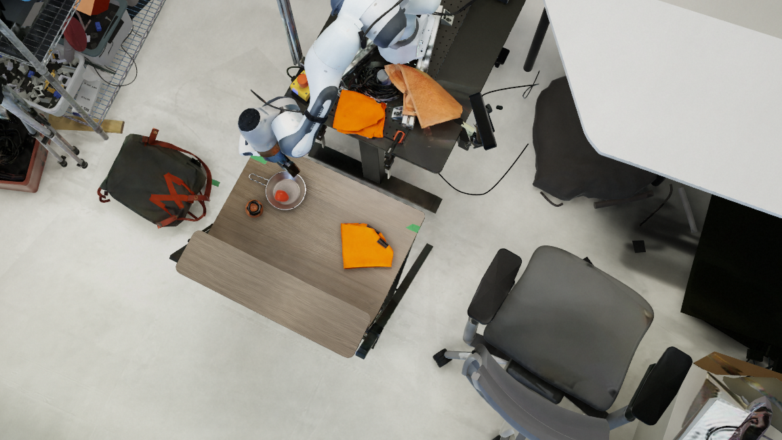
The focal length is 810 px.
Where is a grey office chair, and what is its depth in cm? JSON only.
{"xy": [557, 356], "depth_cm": 272.9}
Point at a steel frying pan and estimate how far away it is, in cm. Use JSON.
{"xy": [298, 187], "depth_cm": 275.1}
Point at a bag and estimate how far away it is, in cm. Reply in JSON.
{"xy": [169, 193], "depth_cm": 336.3}
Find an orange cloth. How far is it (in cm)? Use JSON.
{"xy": [354, 115], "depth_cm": 273.8}
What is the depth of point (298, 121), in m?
2.268
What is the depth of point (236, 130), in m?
3.586
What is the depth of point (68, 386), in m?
3.310
